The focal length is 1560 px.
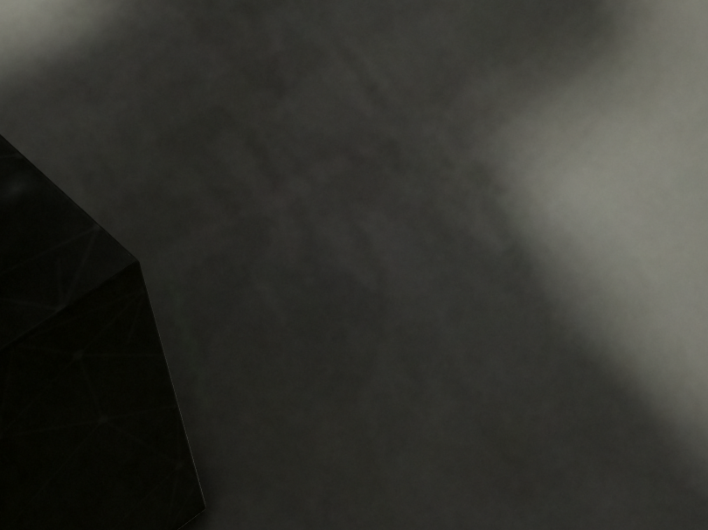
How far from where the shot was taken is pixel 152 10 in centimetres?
69.3

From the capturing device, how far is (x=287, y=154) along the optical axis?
0.626 metres

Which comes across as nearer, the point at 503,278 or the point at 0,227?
the point at 0,227

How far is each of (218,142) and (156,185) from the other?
32mm

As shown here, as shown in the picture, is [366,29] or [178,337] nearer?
[178,337]

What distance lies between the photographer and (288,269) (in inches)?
23.01

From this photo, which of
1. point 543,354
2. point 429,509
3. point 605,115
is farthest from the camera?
point 605,115

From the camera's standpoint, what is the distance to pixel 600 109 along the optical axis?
62.9 centimetres

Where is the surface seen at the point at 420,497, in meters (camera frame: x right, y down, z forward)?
(0.022, 0.076, 0.513)

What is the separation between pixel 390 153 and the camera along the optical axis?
0.621 metres

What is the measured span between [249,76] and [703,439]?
25.3 centimetres

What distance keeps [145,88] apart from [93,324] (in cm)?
25.1

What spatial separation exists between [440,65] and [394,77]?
0.78 inches

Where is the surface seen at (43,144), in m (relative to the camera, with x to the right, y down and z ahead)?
(-0.127, -0.049, 0.641)

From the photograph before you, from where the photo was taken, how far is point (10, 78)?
0.670m

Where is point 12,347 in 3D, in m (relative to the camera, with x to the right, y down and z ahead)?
(-0.089, 0.022, 0.408)

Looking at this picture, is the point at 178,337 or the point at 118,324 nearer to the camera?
the point at 118,324

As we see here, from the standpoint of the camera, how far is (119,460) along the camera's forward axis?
467 millimetres

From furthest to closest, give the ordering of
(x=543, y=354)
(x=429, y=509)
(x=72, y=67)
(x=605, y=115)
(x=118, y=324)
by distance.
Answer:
(x=72, y=67) → (x=605, y=115) → (x=543, y=354) → (x=429, y=509) → (x=118, y=324)

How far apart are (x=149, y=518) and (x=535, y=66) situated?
0.866ft

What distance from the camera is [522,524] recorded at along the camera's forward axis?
0.503 metres

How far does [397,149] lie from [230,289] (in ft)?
0.308

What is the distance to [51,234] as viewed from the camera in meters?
0.433
